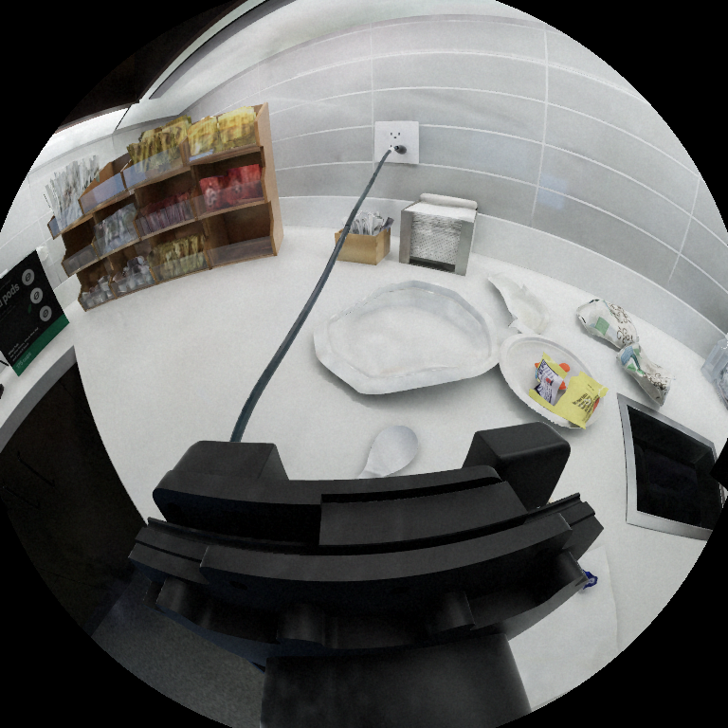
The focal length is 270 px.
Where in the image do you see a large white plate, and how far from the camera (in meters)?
(373, 348), 0.300 meters

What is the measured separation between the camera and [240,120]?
336 mm

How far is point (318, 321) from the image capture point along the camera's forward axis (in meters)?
0.361

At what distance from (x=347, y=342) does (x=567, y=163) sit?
593 mm

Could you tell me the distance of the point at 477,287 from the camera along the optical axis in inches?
17.09

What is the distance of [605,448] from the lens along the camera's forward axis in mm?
195

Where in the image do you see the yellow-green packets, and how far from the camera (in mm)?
(170, 250), 485 mm

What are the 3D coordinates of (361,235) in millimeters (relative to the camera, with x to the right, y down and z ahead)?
(-4, -241, 461)

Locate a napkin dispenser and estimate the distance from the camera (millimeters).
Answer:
(442,234), 433 millimeters

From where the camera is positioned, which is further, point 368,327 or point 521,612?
point 368,327

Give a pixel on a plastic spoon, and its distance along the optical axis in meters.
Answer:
(395,445), 0.222 meters

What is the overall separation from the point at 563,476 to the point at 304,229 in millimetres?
829

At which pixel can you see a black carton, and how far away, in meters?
(65, 323), 0.444 meters

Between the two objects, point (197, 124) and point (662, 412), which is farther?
point (197, 124)

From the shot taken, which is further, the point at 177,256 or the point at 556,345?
the point at 177,256

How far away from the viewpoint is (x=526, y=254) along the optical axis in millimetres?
500

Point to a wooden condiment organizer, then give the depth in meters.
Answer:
(174, 168), 0.355 meters

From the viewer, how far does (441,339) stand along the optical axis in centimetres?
30.6

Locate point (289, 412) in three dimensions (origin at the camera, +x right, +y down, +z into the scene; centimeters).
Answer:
(-7.3, 4.8, 25.1)

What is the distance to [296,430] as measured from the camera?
9.30 inches

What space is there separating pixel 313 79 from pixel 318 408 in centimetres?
84.3

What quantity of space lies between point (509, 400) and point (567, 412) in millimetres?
67

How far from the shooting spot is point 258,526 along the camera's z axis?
37 mm
